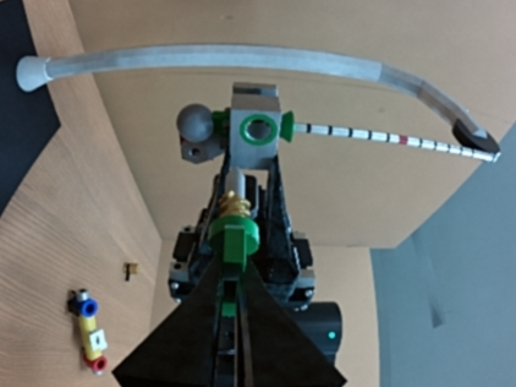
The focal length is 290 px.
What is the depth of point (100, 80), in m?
0.47
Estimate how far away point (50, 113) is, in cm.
33.0
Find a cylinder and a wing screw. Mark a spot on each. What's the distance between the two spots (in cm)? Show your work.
Cylinder: at (94, 345), depth ≈ 41.9 cm
Wing screw: at (235, 208), depth ≈ 10.5 cm
Difference in the image plane ≈ 31.6 cm
Depth difference = 41.9 − 10.5 = 31.4 cm
Distance = √(difference in the image plane² + depth difference²) = √(31.6² + 31.4²) = 44.5 cm
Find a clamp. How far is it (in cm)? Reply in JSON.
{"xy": [247, 104], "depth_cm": 14.3}
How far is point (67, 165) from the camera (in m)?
0.41
